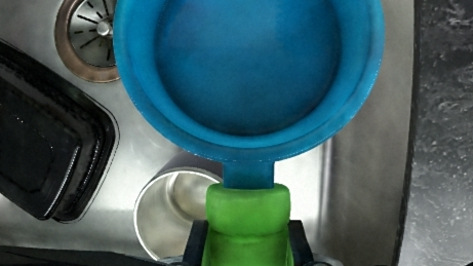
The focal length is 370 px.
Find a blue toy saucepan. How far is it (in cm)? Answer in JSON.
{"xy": [203, 43], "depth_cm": 18.9}
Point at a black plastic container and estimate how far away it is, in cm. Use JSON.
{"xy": [1, 100], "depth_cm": 31.9}
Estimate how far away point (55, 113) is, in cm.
33.1
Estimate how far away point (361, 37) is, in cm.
16.1
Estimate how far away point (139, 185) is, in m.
0.384
